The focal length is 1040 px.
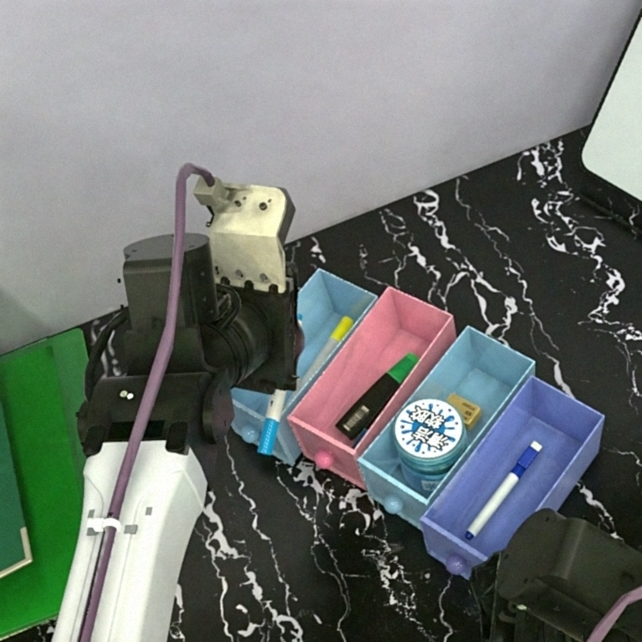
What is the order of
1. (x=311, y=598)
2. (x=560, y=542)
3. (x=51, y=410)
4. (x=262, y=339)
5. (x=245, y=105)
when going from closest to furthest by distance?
(x=560, y=542)
(x=262, y=339)
(x=311, y=598)
(x=245, y=105)
(x=51, y=410)

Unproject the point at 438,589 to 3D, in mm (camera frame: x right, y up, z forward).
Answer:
(102, -234, 904)

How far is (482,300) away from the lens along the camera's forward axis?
106.4 centimetres

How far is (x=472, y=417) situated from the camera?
0.971m

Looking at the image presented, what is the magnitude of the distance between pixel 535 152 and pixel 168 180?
414mm

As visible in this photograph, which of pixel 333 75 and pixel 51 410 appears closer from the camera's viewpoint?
pixel 333 75

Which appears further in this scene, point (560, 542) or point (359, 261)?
point (359, 261)

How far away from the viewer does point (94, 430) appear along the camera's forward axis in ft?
2.009

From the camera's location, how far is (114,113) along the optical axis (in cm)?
95.0

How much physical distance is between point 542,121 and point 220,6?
1.399ft

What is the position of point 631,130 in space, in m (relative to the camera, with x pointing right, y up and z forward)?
(0.317, 0.194, 1.061)

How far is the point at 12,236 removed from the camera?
1023 millimetres

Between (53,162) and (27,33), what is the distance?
14.4cm

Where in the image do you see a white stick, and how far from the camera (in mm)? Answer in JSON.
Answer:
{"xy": [506, 486], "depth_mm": 929}

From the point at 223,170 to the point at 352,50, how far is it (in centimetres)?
17.7

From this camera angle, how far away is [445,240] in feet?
3.659

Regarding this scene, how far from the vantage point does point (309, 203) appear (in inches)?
44.61

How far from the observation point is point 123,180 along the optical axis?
1016 millimetres
